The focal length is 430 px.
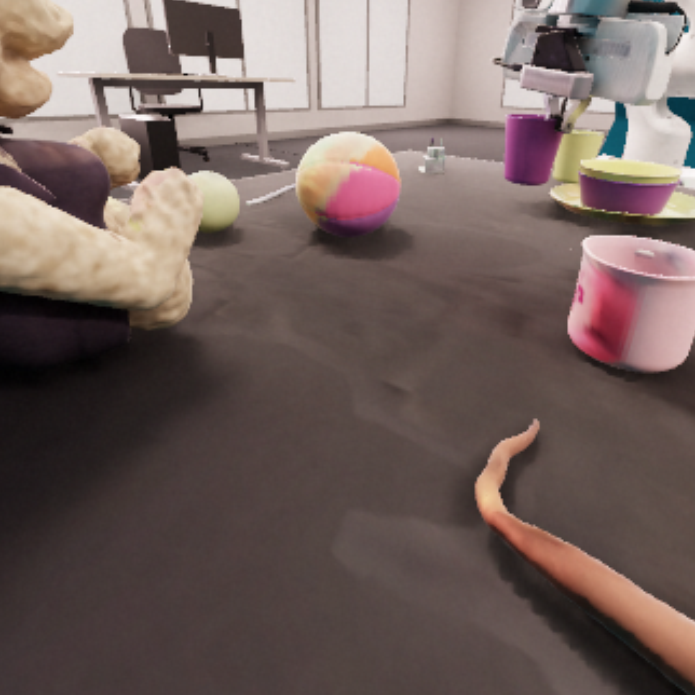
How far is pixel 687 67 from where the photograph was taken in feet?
2.093

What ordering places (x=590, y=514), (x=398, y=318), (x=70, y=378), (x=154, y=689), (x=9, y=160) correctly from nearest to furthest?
(x=154, y=689), (x=590, y=514), (x=9, y=160), (x=70, y=378), (x=398, y=318)

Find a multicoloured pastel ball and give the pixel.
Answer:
[368, 195]

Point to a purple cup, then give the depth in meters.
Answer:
(527,167), 0.493 meters

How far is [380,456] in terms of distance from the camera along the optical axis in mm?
205

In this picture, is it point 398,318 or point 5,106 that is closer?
point 5,106

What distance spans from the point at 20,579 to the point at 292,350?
0.148 metres

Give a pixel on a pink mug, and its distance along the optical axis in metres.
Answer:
[620, 309], 0.227 metres

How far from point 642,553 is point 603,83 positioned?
44.4cm

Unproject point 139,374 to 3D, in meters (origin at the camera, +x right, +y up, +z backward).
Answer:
(-0.111, -0.005, -0.259)

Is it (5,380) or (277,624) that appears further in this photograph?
(5,380)

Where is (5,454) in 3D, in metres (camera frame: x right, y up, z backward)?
(-0.144, -0.037, -0.215)

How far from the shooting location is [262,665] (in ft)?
0.480

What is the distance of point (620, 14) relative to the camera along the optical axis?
34.7cm

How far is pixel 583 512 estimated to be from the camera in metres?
0.178

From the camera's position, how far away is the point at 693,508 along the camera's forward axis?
0.177 m

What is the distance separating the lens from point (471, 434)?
0.213m

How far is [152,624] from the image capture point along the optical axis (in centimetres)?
15.7

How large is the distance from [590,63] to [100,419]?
528 mm

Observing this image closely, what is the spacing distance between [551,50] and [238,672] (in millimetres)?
546
